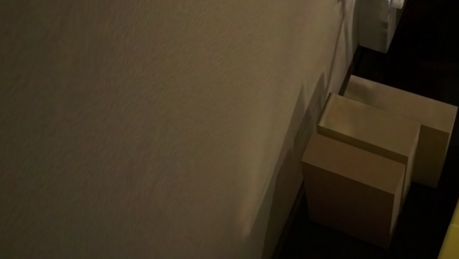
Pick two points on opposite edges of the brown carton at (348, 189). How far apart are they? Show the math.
Actual size ≈ 38.1 cm
Edges: (302, 173), (399, 208)
Size in pixels = sqrt((399 - 302)^2 + (208 - 173)^2) = 103 px
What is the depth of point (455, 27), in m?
4.094
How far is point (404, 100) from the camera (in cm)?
331.0
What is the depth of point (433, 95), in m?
3.970
